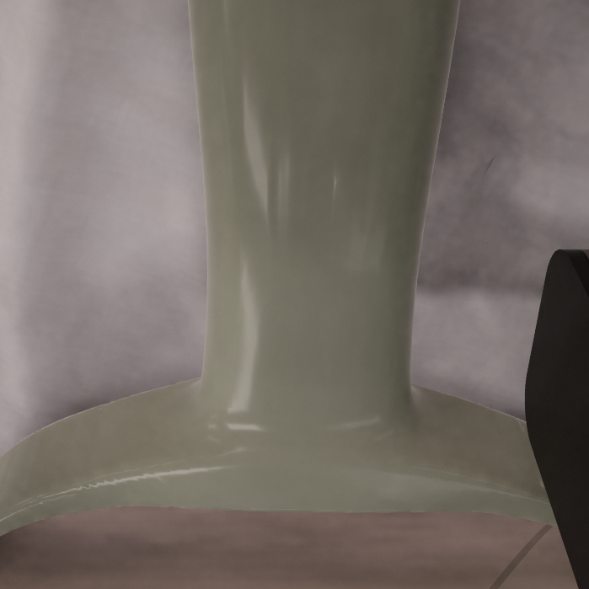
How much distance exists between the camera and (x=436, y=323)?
0.168 m

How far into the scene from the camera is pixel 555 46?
0.453 feet

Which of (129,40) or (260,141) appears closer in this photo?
(260,141)

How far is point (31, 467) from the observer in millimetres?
135

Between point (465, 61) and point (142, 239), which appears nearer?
point (465, 61)

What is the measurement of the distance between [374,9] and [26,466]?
80 millimetres

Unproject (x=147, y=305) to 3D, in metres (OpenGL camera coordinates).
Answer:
(-0.025, -0.002, -0.167)

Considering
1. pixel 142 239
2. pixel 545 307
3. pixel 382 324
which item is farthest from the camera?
pixel 142 239

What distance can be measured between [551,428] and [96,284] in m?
0.094

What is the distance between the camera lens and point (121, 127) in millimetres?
147

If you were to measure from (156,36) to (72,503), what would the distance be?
66mm

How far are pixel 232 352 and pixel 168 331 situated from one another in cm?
5.6

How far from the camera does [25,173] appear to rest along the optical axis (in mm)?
147

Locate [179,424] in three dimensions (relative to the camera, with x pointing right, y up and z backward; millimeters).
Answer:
(-15, -17, -128)

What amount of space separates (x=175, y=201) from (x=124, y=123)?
15 mm

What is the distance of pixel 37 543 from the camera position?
0.160 metres

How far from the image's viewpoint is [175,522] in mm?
165

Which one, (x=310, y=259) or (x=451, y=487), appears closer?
(x=310, y=259)

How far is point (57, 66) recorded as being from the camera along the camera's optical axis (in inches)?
5.43

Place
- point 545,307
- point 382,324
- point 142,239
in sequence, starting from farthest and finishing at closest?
point 142,239, point 382,324, point 545,307

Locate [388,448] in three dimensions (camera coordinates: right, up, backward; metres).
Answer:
(0.012, -0.019, -0.124)

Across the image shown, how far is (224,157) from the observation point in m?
0.102

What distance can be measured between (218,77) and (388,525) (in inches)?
3.68
